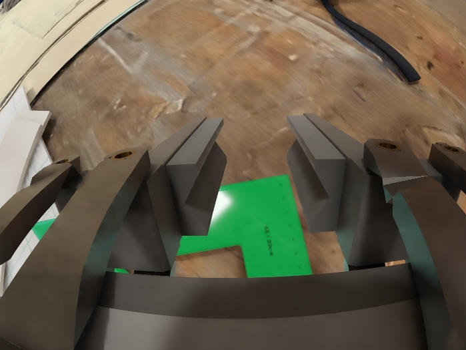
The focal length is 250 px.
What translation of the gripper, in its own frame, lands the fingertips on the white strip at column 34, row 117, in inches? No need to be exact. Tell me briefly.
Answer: Estimate: 10 inches left, 1 inch up and 4 inches forward.
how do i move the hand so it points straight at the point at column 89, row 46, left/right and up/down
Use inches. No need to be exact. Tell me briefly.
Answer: Adjust 9 inches left and 3 inches up.
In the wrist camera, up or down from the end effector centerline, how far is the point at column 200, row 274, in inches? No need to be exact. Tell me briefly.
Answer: The point at column 200, row 274 is 4 inches down.
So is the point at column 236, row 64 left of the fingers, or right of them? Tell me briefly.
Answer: The answer is left.
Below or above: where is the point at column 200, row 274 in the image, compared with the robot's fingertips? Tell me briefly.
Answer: In the image, the point at column 200, row 274 is below the robot's fingertips.
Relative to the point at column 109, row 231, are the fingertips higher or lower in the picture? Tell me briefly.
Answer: In the picture, the fingertips appear higher than the point at column 109, row 231.
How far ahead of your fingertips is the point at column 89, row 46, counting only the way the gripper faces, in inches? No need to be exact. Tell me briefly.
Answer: 8 inches or so.
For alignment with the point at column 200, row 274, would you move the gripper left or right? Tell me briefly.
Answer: left
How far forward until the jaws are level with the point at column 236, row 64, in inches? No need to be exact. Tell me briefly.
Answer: 5 inches more.
